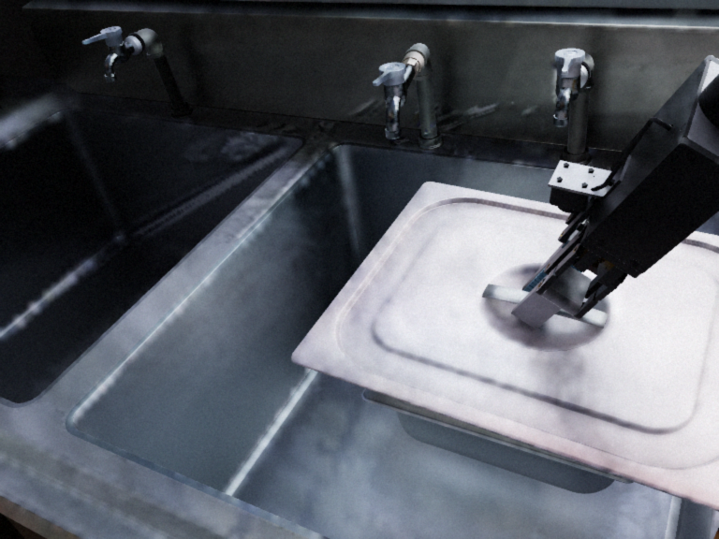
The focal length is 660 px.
What distance is the tap lever seen at (565,63) from the camera at?
Answer:
63.3 centimetres
Between the spot at pixel (241,472) and the spot at pixel (143,69), how much farther out is the latter?
Answer:
25.2 centimetres
Please compute the straight-line distance between the spot at pixel (130,478) and the spot at pixel (484,224).
Answer:
37.4 centimetres
